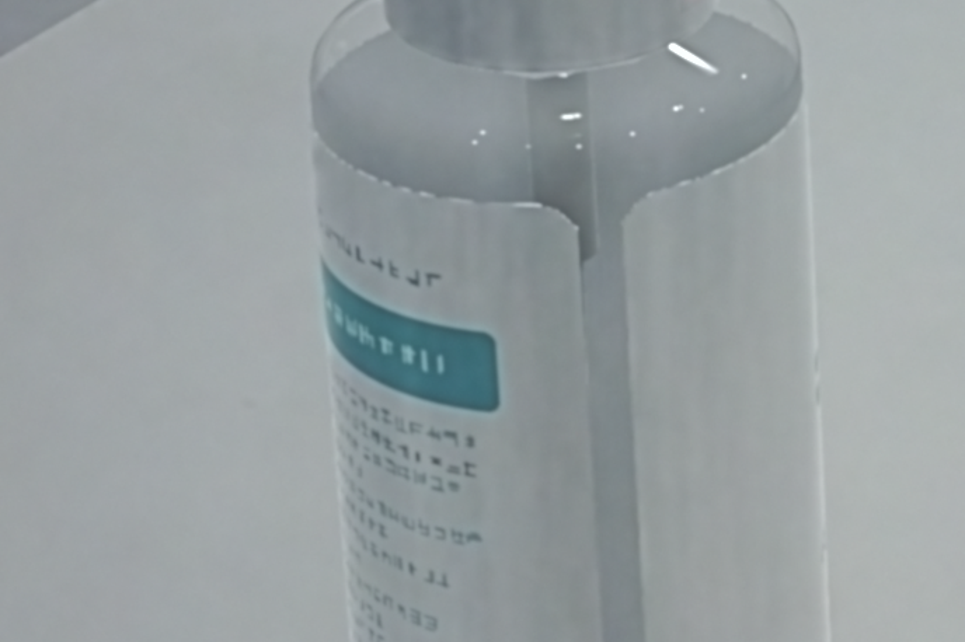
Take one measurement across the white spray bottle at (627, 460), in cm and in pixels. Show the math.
Real span ≈ 3.9 cm
Edge pixels: (338, 484), (821, 445)
Apparent span = √((821 − 338)² + (484 − 445)²) = 485 px
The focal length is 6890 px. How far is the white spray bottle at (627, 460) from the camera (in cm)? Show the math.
Depth = focal length × real span / apparent span = 6890 × 3.9 / 485 = 55.4 cm
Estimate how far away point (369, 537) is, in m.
0.554
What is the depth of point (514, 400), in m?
0.538
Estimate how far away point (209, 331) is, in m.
0.702
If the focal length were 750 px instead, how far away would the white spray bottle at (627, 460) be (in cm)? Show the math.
Depth = focal length × real span / apparent span = 750 × 3.9 / 485 = 6.0 cm
